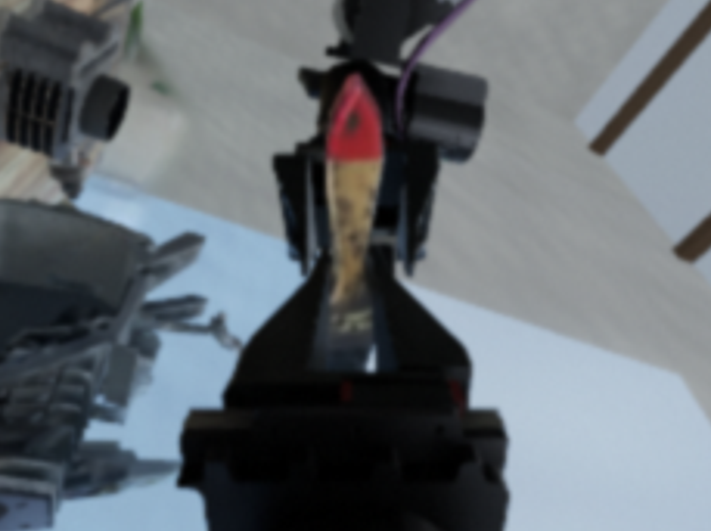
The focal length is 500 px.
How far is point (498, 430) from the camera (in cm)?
12.3
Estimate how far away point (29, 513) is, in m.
0.301
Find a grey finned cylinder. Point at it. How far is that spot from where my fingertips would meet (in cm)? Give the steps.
Where the fingertips would meet: at (351, 277), depth: about 21.2 cm
Grey finned cylinder: at (38, 69), depth: about 40.0 cm
Forward = object depth - fingertip depth = 40.0 - 21.2 = 18.8 cm
Right of the fingertips: about -24.8 cm
Down from the fingertips: about -14.2 cm
Total distance = sqrt(forward^2 + right^2 + down^2) = sqrt(18.8^2 + (-24.8)^2 + (-14.2)^2) = 34.2 cm
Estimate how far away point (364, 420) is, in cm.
11.8
